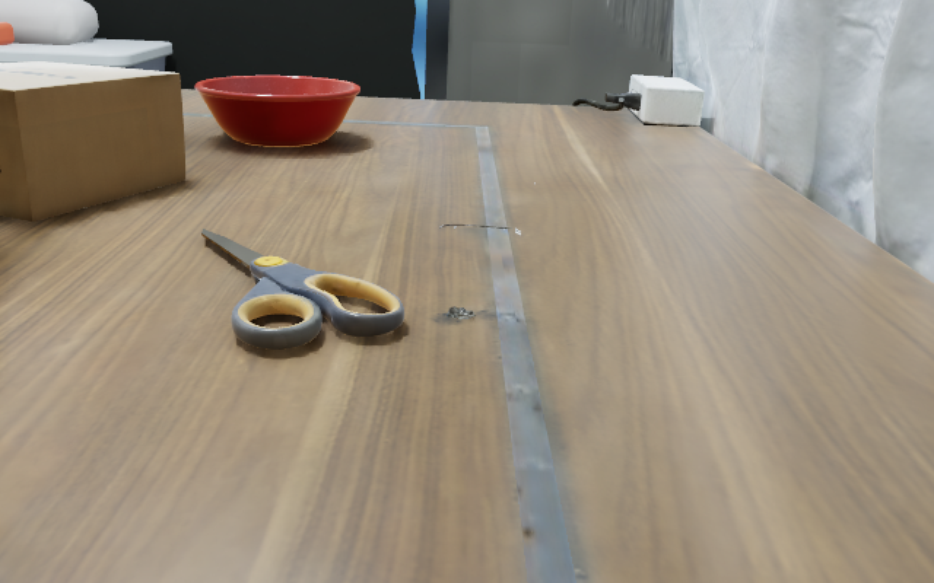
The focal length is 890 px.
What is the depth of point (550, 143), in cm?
95.3
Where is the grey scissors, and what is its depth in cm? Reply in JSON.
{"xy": [292, 292], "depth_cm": 45.8}
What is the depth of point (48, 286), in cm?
48.1
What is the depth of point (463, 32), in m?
2.35
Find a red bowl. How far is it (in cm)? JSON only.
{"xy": [244, 115], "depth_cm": 83.7}
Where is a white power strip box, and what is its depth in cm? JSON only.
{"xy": [682, 102], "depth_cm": 108.7}
